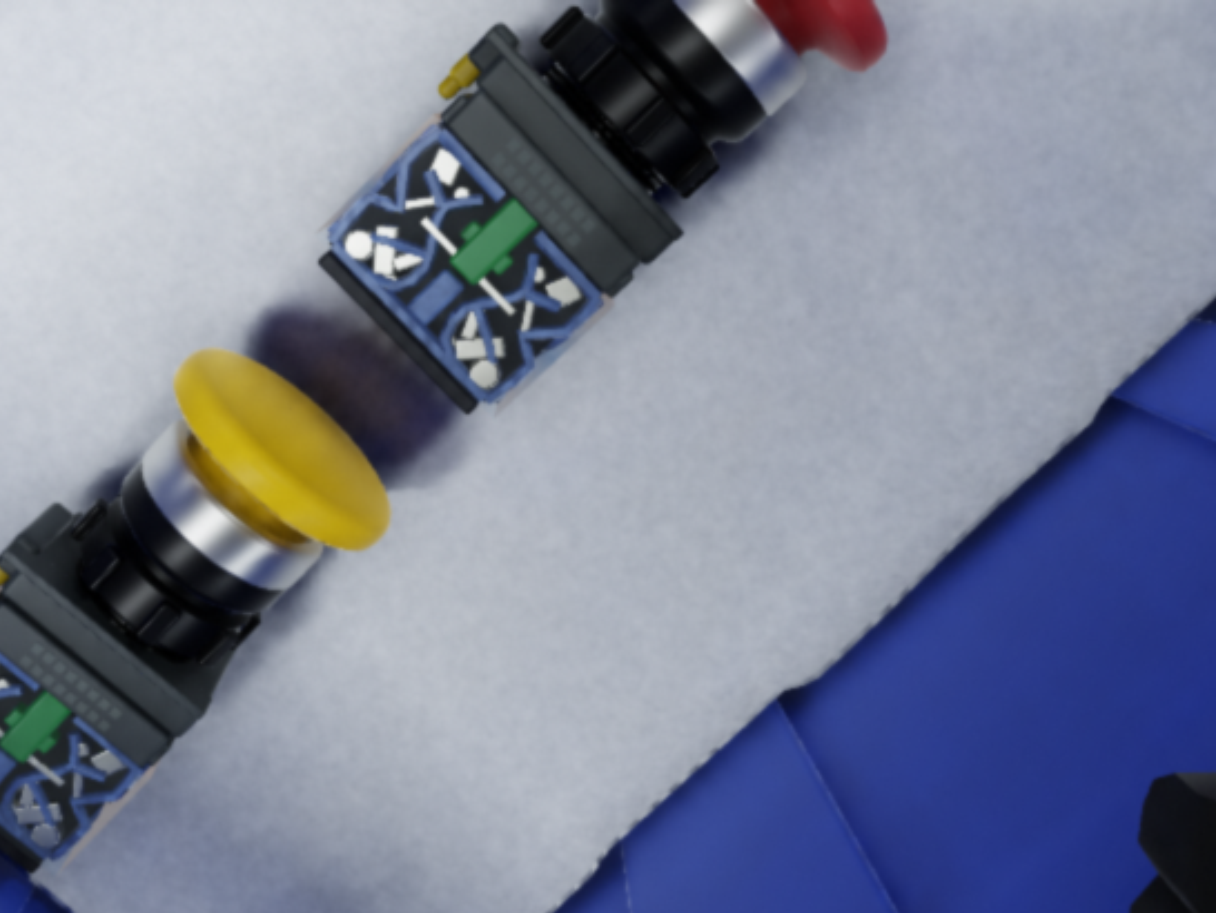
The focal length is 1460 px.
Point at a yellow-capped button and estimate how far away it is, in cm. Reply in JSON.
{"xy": [74, 733], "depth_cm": 21.6}
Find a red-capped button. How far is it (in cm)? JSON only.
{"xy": [620, 105], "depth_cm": 19.5}
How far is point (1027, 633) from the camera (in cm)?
20.4
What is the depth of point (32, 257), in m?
0.231
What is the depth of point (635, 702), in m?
0.247
